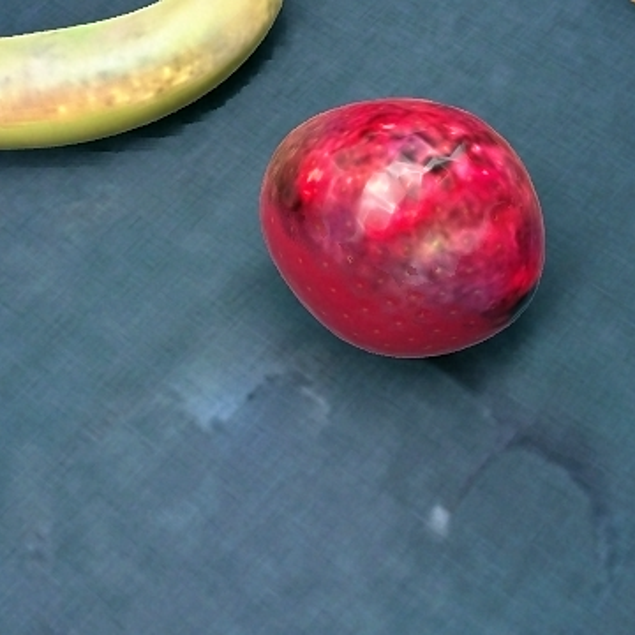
[INFO] depth at the dark red fruit (inches): 11.8
[INFO] camera-to-yellow banana at 164,71 distance (inches): 14.9
[INFO] required jaw opening for the dark red fruit (inches): 3.0
